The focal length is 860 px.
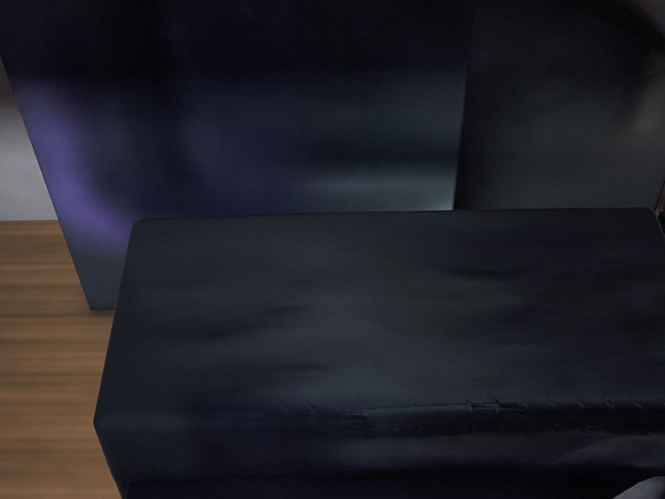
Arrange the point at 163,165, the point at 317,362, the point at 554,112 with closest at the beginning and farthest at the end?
the point at 317,362 < the point at 163,165 < the point at 554,112

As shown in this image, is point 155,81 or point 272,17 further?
point 155,81

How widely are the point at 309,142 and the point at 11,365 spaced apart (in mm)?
410

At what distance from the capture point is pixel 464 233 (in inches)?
29.90

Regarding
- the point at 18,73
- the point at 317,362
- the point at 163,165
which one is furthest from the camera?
the point at 163,165

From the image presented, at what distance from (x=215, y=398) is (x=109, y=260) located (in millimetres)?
302

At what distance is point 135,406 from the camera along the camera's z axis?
2.119 feet

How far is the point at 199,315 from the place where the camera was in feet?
2.313

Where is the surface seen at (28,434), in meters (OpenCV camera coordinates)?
(-0.303, 0.184, 0.849)

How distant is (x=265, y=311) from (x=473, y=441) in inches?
7.64

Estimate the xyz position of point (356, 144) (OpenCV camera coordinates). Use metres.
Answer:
(0.021, -0.095, 0.782)

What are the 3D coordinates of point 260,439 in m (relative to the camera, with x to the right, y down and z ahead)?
(-0.054, 0.143, 0.648)

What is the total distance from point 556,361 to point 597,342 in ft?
0.129

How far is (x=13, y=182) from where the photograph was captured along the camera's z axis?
105.0cm

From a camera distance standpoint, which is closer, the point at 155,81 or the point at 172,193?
the point at 155,81

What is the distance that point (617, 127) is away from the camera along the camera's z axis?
0.876 meters

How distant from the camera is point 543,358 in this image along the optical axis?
2.185ft

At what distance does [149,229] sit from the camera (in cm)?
77.3

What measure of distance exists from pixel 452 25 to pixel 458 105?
0.080 meters

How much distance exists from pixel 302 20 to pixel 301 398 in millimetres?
298

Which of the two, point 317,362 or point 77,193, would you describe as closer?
point 317,362

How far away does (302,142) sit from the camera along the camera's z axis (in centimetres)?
78.0

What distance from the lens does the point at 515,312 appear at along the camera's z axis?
2.287 feet
